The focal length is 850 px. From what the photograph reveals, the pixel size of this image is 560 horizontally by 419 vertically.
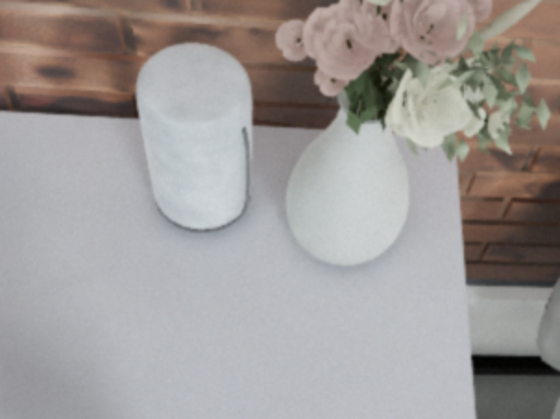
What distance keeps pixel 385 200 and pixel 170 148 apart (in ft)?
0.602

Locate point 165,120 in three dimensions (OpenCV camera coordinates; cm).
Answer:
(-8.7, -6.9, 67.5)

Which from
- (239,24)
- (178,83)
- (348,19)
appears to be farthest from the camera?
(239,24)

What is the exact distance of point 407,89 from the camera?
583mm

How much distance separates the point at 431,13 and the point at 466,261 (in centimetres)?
68.5

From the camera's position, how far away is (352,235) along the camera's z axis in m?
0.747

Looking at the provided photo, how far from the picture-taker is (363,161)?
69.2 cm

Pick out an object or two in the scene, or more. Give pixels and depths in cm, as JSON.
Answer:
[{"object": "flower bouquet", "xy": [365, 32], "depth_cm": 56.7}]

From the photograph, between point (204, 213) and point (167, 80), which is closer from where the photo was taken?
point (167, 80)

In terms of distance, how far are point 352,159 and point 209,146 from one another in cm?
11.4

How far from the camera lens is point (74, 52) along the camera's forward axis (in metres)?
0.837

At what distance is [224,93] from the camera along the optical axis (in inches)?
26.99

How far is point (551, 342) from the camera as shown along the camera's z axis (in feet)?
3.115

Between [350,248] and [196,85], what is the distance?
19.9cm

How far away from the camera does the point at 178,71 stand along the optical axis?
0.694 metres

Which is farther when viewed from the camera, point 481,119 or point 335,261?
point 335,261

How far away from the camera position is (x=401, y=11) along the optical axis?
57.4 centimetres

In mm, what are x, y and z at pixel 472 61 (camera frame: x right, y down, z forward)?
(139, -108, 602)
